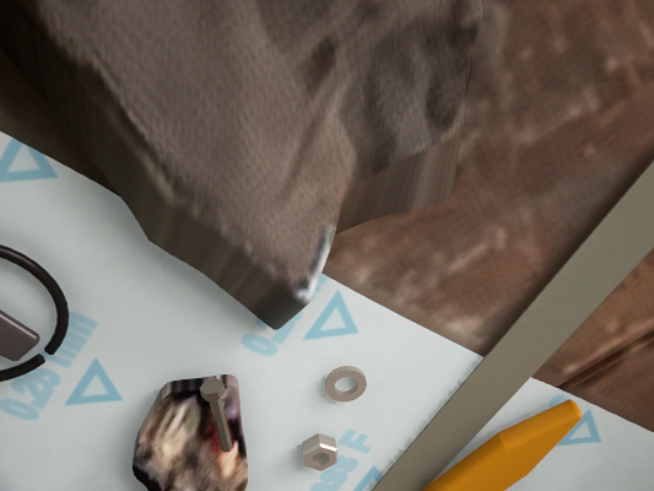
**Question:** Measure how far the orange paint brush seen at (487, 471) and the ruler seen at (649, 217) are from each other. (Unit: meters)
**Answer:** 0.108 metres

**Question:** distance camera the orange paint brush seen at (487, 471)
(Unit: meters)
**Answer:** 0.291 metres

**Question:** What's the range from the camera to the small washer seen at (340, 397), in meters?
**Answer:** 0.277 metres

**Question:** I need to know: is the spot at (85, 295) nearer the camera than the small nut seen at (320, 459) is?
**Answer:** Yes

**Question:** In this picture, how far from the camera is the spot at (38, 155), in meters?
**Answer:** 0.221 metres

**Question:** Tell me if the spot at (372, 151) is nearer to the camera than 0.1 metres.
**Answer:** No

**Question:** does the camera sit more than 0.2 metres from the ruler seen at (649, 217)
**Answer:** Yes

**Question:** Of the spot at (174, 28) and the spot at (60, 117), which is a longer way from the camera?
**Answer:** The spot at (60, 117)

